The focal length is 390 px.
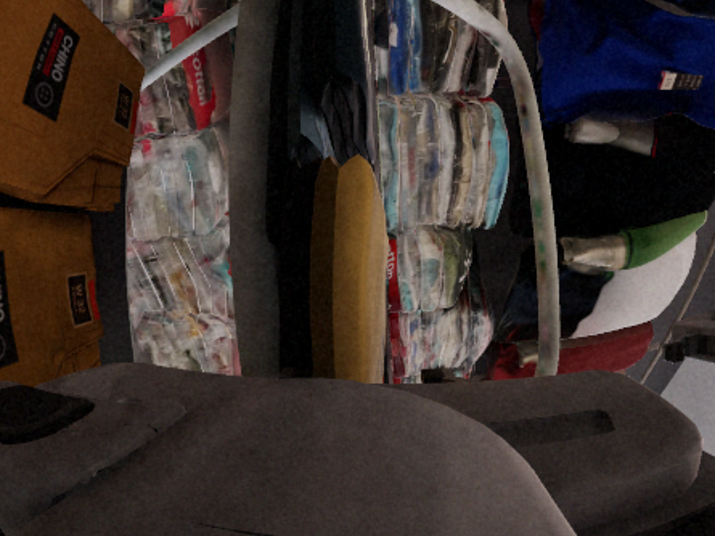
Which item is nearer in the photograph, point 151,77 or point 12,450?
point 12,450

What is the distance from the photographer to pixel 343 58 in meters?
0.162

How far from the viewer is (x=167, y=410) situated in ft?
0.171

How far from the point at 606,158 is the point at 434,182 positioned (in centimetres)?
41.3

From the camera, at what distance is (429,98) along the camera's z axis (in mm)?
695

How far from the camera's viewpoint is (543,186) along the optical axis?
0.407 metres

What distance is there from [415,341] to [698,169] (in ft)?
3.075

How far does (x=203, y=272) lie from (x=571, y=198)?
3.059 ft

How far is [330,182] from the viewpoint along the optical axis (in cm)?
15.1

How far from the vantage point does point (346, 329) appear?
0.152 m

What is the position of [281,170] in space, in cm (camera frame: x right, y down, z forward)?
(-3.9, -4.9, 19.5)

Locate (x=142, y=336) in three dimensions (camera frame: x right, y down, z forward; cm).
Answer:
(-68.8, 23.0, 111.7)

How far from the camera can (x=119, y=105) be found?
0.311 m

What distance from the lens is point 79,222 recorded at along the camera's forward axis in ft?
0.981

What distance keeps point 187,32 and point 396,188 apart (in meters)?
0.557

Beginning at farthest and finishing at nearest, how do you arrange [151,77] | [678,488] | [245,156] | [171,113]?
[171,113] > [151,77] > [245,156] > [678,488]

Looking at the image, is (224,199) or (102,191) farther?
(224,199)

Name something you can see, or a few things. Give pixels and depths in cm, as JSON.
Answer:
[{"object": "navy folded pants", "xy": [336, 45], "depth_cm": 16.1}, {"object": "mustard pants", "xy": [344, 214], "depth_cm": 15.0}]
